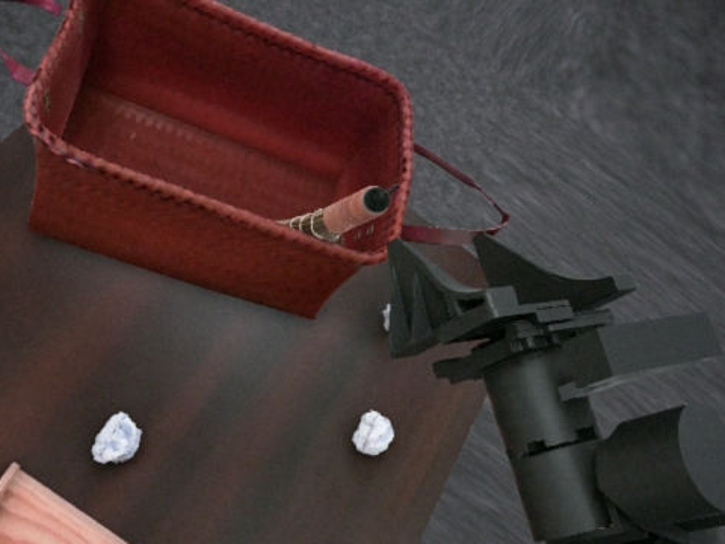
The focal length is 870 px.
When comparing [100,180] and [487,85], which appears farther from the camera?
[487,85]

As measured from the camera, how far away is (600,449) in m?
0.481

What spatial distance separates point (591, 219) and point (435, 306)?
196.2 centimetres

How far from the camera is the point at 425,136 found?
2.297 meters

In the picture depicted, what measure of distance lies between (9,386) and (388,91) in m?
0.504

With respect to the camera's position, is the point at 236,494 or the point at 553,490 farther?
the point at 236,494

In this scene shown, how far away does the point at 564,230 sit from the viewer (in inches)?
92.21

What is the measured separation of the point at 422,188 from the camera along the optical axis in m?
2.198

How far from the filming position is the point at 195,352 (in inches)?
35.39

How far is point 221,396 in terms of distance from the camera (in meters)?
0.887

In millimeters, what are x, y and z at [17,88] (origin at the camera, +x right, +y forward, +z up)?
(-738, 1834, 393)

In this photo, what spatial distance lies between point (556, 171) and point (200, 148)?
1604 mm

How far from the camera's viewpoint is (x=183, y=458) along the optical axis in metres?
0.838

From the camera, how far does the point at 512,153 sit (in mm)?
2412

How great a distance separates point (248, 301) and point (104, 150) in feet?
0.776

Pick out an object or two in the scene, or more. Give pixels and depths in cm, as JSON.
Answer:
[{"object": "red storage basket", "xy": [165, 86], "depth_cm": 99.3}, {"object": "broom", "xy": [334, 218], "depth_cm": 75.3}, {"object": "white crumpled paper ball", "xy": [117, 449], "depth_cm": 77.5}]

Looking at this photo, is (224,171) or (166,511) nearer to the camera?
(166,511)

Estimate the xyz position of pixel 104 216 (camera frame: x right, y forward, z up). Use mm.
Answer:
(-252, 844, 54)
